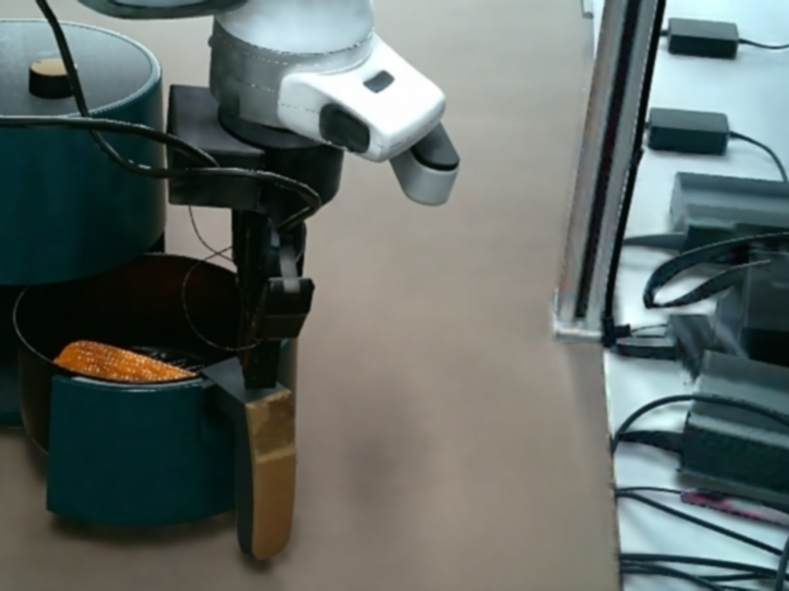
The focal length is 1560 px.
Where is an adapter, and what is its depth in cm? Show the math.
Position in the image: (693, 136)
Endpoints: (648, 127), (729, 135)
Size in pixels = sqrt((729 - 648)^2 + (135 - 127)^2) = 81 px
True size: about 8.8 cm
Distance from the camera = focal length * true size / size in pixels = 1560 * 8.8 / 81 = 169.5 cm
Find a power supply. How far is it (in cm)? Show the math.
Position in the image: (707, 446)
Endpoints: (736, 485), (754, 412)
Size in pixels = sqrt((754 - 736)^2 + (485 - 412)^2) = 75 px
True size: about 5.7 cm
Distance from the camera = focal length * true size / size in pixels = 1560 * 5.7 / 75 = 118.6 cm
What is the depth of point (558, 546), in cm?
109.9
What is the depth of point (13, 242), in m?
1.10
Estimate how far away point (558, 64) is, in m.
1.94
